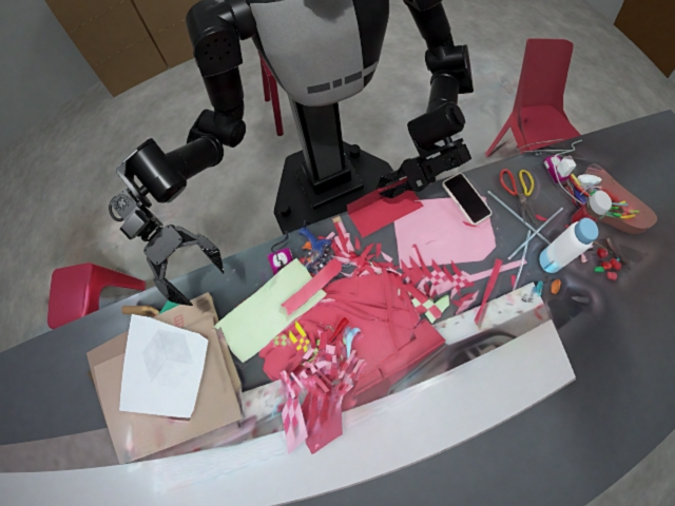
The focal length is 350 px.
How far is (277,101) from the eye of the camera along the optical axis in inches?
73.32

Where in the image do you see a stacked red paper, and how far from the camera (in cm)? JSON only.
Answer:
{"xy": [368, 289], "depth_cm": 93.7}

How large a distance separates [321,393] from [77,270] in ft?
4.491

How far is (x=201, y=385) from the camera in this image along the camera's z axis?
2.811ft

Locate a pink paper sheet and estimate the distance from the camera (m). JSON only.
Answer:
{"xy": [436, 220], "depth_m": 1.001}

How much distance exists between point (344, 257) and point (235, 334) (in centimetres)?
37.2

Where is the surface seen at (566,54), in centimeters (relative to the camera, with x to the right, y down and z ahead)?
(107.6, -93.2, 120.8)

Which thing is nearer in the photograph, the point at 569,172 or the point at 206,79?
the point at 206,79

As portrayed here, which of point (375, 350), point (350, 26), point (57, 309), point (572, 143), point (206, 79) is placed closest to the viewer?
point (350, 26)

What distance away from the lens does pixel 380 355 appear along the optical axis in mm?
862

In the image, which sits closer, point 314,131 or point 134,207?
point 134,207

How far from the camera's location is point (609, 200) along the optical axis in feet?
2.647

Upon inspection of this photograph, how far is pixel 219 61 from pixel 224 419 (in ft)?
2.773

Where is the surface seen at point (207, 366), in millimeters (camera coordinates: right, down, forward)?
(-355, 309, 875)

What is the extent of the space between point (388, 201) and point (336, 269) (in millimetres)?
265

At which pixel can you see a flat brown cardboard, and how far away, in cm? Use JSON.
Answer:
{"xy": [218, 389], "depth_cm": 85.1}

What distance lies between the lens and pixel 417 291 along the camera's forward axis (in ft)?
2.980

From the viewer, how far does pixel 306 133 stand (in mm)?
1174

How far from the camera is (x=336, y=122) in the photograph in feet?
3.906

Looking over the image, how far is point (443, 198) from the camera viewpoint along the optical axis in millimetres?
1023
